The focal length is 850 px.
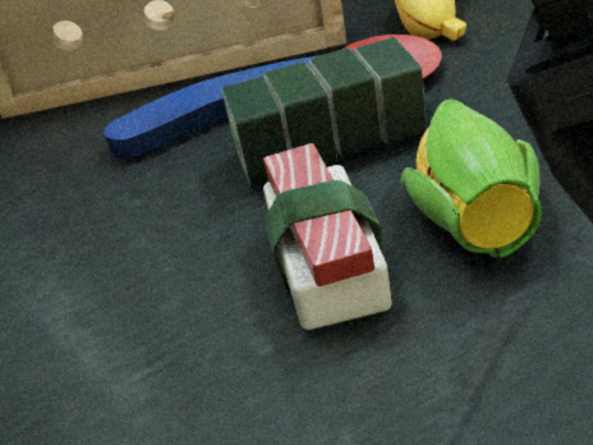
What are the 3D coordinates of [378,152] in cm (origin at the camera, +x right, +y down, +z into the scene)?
(3.9, -3.3, 40.8)

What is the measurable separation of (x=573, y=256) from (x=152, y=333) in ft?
0.549

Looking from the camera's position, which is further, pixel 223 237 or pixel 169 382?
pixel 223 237

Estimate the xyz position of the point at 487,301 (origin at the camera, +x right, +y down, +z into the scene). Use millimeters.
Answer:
(72, 30, 320)

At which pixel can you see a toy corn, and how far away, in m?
(465,137), 0.326 m

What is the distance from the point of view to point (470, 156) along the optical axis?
0.320m

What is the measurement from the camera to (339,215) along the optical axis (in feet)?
1.040

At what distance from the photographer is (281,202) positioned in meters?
0.328

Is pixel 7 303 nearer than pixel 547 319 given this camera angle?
No

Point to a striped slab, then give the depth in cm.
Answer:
(349, 249), 30.1 cm

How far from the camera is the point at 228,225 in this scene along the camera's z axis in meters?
0.382

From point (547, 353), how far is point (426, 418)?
50 mm

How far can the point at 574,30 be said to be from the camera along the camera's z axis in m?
0.147

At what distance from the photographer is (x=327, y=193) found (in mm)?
327

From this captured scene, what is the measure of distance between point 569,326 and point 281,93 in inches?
6.49

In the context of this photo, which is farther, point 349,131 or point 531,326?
point 349,131

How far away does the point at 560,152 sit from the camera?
15.3 cm

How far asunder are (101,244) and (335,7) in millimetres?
198

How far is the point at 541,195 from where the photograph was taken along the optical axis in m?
0.364
